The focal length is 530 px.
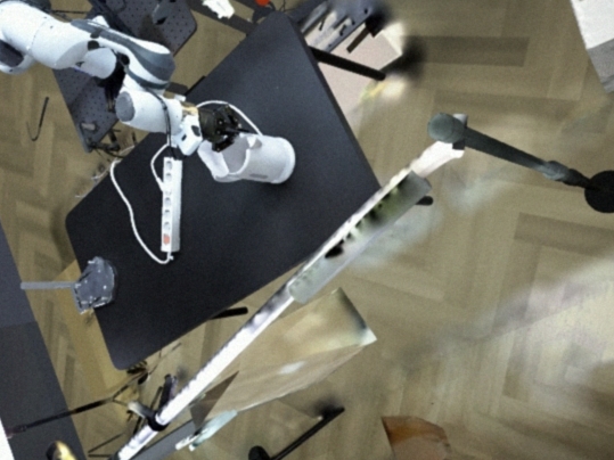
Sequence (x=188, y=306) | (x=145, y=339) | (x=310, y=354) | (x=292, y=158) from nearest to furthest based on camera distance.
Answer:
1. (x=310, y=354)
2. (x=292, y=158)
3. (x=188, y=306)
4. (x=145, y=339)

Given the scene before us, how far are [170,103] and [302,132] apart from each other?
0.431 m

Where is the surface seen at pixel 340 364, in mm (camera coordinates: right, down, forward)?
(64, 262, 1034)

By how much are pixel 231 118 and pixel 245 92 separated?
0.284 meters

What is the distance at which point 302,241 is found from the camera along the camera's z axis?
1.563m

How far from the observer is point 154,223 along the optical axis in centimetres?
190.9

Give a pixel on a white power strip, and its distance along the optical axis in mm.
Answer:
(171, 246), 1808 mm

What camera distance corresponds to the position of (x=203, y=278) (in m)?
1.783

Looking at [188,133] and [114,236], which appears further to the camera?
[114,236]

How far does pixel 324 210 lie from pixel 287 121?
11.49 inches

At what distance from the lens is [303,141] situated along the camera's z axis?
1.554m

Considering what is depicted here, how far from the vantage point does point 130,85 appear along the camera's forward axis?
49.51 inches

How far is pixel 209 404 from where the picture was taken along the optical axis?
1.011 m

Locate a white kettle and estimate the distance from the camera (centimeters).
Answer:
[254,148], 143.1 centimeters

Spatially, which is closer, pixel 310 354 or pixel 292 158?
pixel 310 354

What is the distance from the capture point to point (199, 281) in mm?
1792

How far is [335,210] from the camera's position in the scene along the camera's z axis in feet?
4.923

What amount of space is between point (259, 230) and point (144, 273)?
564 mm

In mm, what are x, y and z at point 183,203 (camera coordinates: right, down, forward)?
(-423, -92, 1825)
